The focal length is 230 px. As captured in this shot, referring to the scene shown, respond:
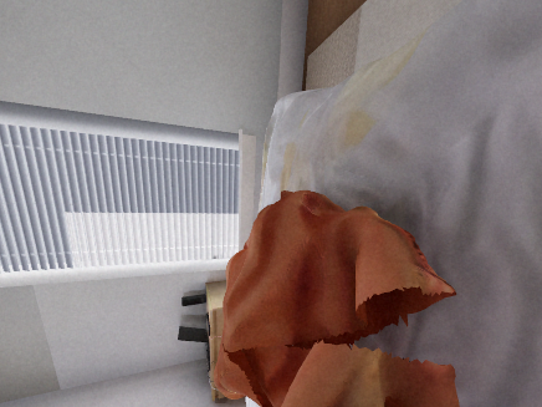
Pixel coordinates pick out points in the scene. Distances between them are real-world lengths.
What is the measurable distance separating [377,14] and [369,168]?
1362mm

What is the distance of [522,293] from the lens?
121mm

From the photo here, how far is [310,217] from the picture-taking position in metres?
0.21

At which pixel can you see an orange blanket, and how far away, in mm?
(292,258), 177 mm

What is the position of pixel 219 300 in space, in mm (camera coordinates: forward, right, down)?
(1667, -370, 767)

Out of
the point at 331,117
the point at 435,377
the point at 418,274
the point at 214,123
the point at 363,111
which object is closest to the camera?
the point at 435,377

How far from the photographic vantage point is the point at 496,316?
0.13 m

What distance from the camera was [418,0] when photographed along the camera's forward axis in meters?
1.02

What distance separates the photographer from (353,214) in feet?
0.64

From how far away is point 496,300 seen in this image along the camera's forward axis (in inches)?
5.18

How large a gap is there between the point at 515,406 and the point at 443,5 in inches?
48.49

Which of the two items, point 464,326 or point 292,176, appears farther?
point 292,176

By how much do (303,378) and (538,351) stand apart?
6.08 inches

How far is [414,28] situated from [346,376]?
1.33 meters

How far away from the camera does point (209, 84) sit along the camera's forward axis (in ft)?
5.99

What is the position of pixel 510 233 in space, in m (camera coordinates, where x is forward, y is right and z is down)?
(0.129, 0.148, 0.021)

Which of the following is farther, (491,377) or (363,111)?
(363,111)

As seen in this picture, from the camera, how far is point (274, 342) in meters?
0.17
